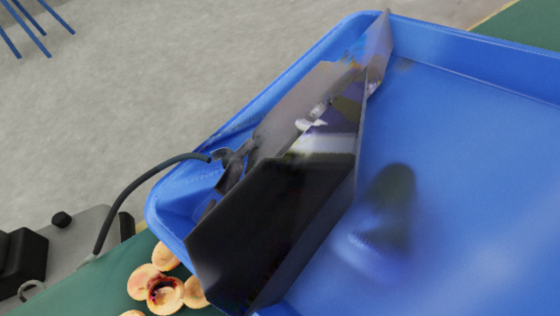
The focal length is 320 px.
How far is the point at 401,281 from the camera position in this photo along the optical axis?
164 millimetres

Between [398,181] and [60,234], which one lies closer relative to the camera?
[398,181]

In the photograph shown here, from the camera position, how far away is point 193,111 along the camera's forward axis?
1359 millimetres

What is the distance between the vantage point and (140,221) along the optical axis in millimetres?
1070

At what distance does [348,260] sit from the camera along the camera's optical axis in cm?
17.5

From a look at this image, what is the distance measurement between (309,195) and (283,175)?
1.9 cm

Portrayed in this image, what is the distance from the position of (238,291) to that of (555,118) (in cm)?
22.4

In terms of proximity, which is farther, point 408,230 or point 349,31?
point 349,31

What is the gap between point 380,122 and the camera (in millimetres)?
230

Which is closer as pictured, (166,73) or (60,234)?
(60,234)

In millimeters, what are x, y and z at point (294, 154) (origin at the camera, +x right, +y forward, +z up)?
(8, 175, 2)

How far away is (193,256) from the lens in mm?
151

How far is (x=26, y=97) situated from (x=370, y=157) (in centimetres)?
202.7

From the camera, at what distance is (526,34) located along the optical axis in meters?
0.260

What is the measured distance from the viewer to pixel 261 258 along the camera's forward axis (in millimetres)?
144

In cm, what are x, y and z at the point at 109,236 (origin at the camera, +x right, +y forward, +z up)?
(-45.4, 85.3, -20.9)

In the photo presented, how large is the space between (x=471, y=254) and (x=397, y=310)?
50 millimetres

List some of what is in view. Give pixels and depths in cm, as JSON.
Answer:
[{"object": "black cable", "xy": [195, 156], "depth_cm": 19.6}]
